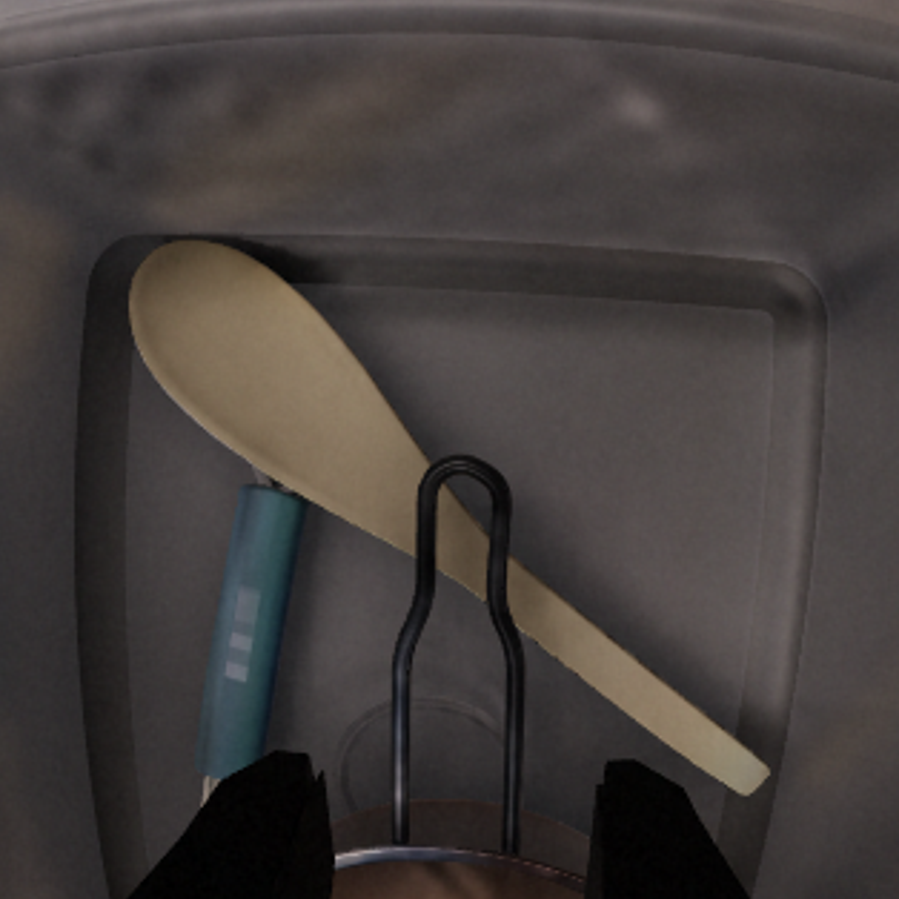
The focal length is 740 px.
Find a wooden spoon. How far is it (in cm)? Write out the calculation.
Position in the image: (313, 442)
Endpoints: (235, 450), (344, 341)
Span in pixels = √((344 − 235)² + (450 − 341)²) = 154 px
Real span ≈ 2.8 cm
Depth = focal length × real span / span in pixels = 740 × 2.8 / 154 = 13.5 cm
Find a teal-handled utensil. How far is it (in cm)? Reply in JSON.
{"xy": [224, 728], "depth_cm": 12.4}
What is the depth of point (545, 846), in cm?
11.8
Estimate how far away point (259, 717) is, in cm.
12.6
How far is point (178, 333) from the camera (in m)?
0.133
